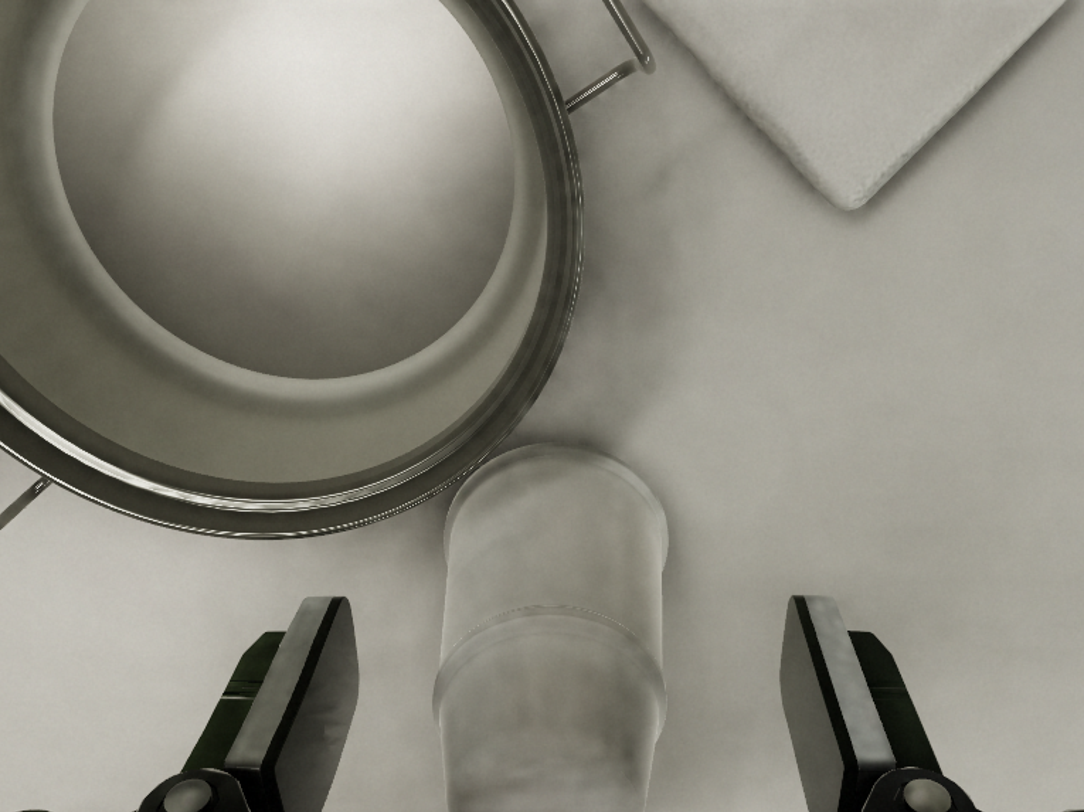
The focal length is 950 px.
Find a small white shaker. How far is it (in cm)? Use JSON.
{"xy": [503, 720], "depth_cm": 13.1}
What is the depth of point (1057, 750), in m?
0.224
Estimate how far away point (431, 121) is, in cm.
15.7
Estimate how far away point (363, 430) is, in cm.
16.7
